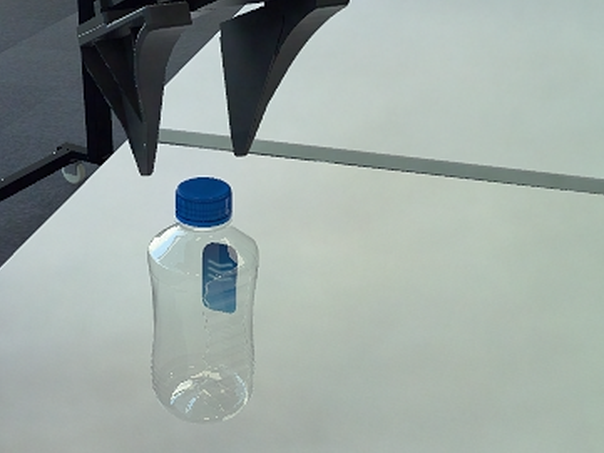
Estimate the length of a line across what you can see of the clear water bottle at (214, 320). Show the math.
Physical size ≈ 5.7 cm
Edge pixels: (153, 320), (252, 320)
Apparent size = 252 - 153 = 99 px
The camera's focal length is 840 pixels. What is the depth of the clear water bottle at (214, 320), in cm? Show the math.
Distance = focal length · physical size / apparent size = 840 · 5.7 / 99 = 48.4 cm
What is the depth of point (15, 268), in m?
0.677
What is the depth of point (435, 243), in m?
0.709
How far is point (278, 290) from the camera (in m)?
0.645
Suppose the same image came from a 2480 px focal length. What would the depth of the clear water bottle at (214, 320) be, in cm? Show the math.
Distance = focal length · physical size / apparent size = 2480 · 5.7 / 99 = 142.8 cm
